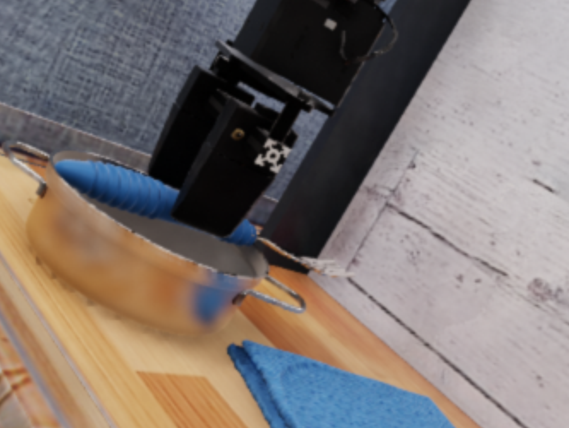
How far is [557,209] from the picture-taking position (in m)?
0.395

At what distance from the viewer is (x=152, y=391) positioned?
0.248 m

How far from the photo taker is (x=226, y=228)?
0.310m

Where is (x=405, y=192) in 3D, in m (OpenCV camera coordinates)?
(0.073, -0.013, 0.459)

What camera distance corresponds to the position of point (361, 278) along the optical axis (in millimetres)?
466

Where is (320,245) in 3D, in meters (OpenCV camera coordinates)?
(0.023, 0.019, 0.487)

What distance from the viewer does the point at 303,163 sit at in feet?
1.483

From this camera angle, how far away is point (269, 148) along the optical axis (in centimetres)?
28.0

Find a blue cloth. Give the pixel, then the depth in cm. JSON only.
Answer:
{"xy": [310, 411], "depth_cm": 28.9}

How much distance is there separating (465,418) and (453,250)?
3.50 inches

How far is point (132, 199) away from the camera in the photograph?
309 mm

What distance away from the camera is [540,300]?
0.391 metres

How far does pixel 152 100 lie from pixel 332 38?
149mm
